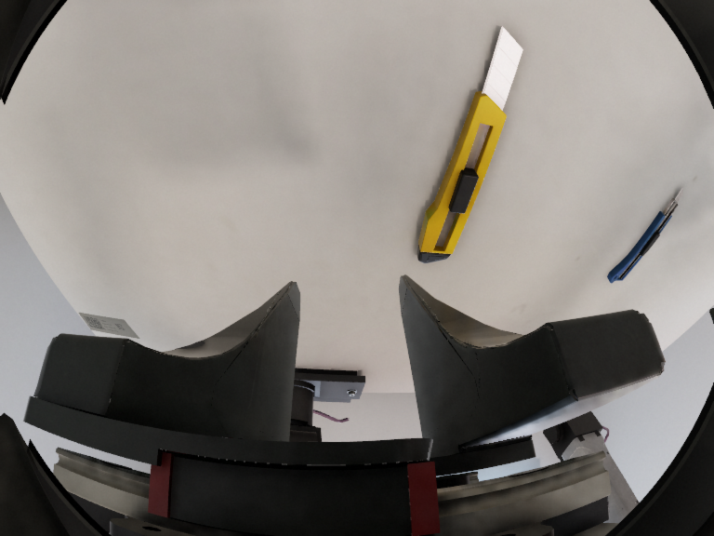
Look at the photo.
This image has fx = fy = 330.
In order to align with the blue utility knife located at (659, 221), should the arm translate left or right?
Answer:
right
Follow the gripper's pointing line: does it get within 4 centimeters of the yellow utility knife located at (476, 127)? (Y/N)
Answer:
N
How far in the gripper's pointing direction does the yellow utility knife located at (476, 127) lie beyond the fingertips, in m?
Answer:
0.097 meters
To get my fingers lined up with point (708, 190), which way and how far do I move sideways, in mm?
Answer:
412 millimeters to the right
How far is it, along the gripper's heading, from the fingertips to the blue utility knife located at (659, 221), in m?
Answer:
0.089 meters
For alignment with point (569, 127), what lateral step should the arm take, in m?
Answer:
0.164 meters to the right
